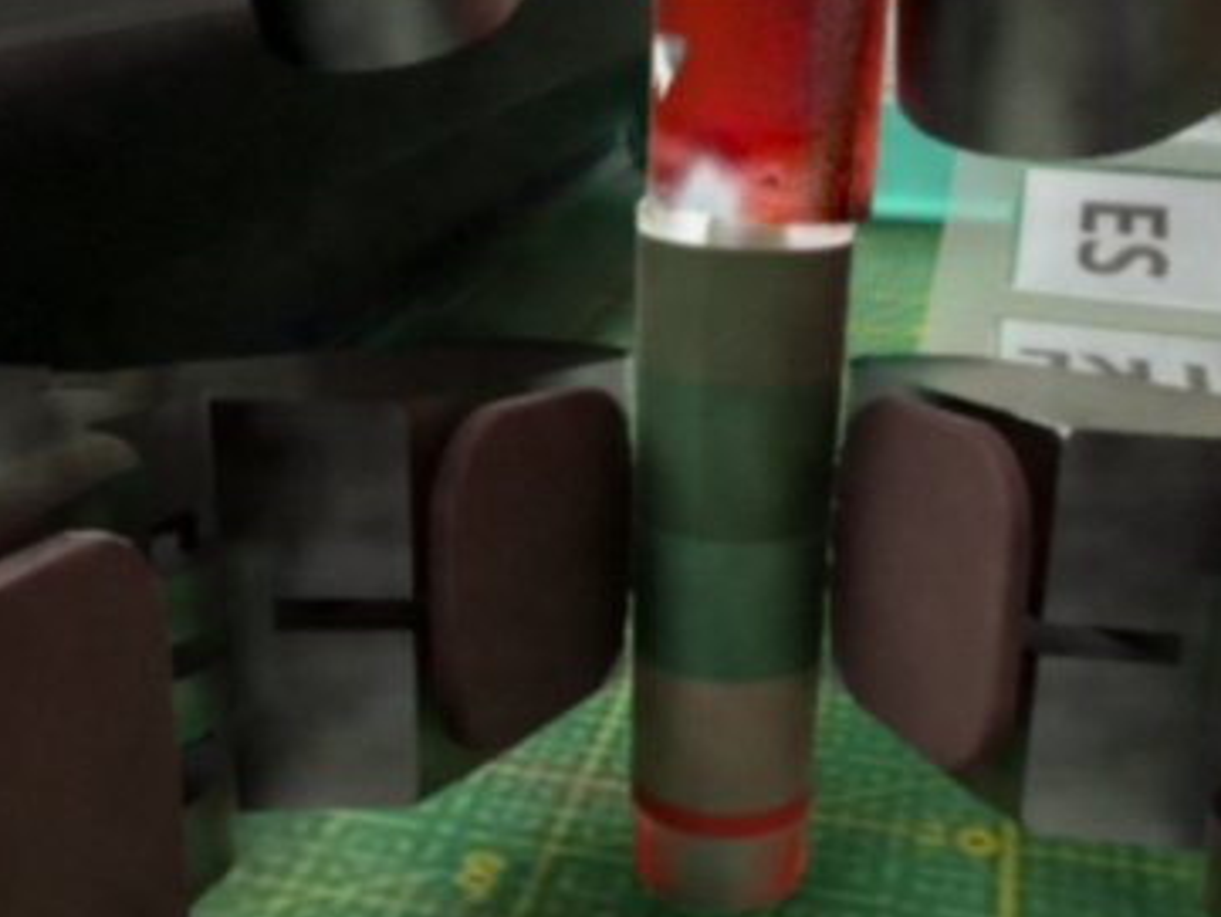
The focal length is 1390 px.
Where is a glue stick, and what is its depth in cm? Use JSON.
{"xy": [745, 516], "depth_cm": 12.5}
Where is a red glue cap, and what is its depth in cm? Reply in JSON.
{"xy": [789, 76], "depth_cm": 11.1}
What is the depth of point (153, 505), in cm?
9.0
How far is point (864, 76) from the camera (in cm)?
11.4
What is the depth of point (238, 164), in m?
0.185
